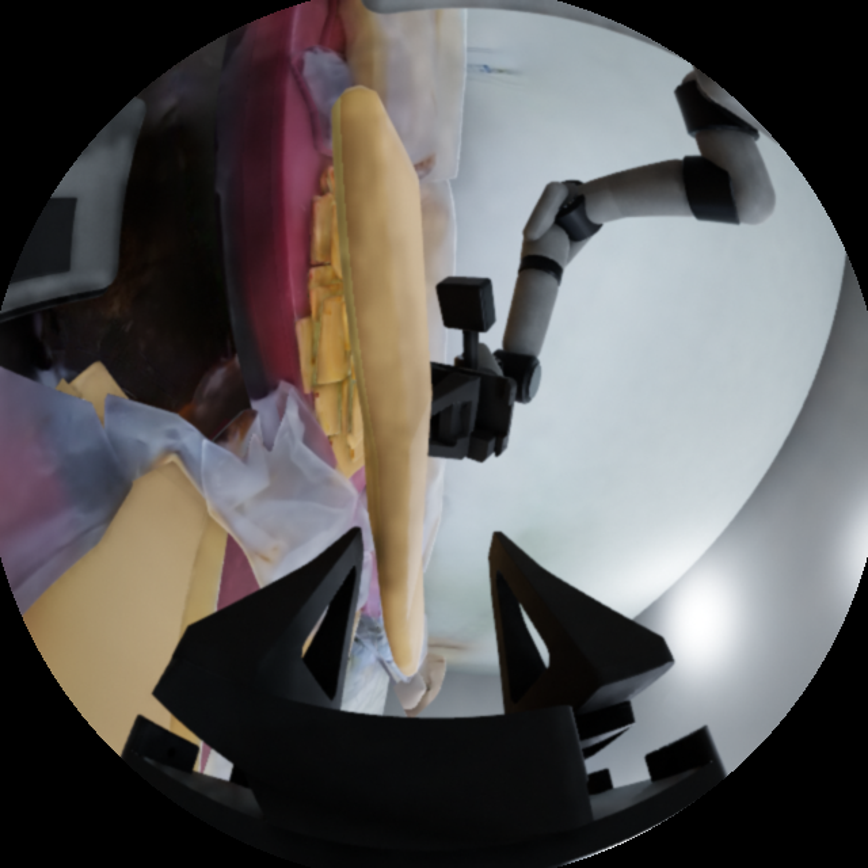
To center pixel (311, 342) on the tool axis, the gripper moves 7.6 in left and 1.3 in up.
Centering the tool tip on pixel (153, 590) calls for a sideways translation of 13.1 in left.
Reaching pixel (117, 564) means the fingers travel 13.4 in left, 4.8 in down and 1.2 in forward.
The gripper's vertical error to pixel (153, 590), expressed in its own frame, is 7.2 in down.
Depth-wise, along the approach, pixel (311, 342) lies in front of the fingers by 15.5 in.
